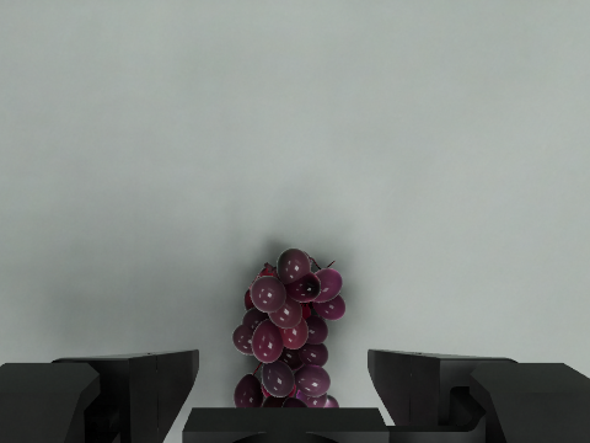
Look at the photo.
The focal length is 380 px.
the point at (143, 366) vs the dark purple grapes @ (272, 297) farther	the dark purple grapes @ (272, 297)
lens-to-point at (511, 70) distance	22.8 cm
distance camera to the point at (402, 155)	22.8 cm
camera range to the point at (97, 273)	21.4 cm
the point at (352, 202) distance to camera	23.0 cm
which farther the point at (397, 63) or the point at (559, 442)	the point at (397, 63)
